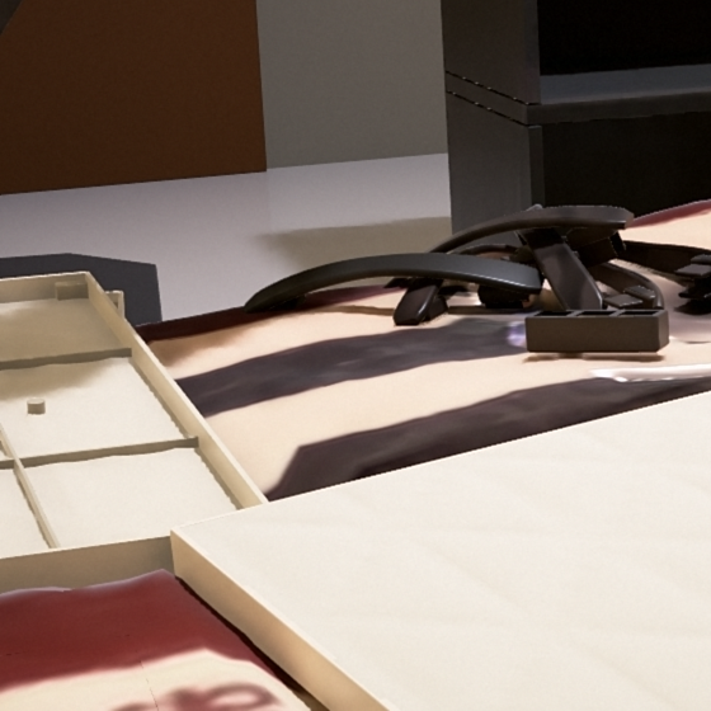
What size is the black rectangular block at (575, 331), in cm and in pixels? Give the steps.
True size: about 4.5 cm
Opposite edges: (525, 331), (669, 331)
Size in the image = 669 - 525 = 144 px
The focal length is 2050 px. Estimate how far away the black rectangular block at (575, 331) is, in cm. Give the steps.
Depth = focal length * true size / size in the image = 2050 * 4.5 / 144 = 64.1 cm
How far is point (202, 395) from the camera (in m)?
0.655
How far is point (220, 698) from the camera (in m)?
0.405
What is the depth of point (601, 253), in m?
0.740
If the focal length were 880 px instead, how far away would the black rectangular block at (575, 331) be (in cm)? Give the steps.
Depth = focal length * true size / size in the image = 880 * 4.5 / 144 = 27.5 cm
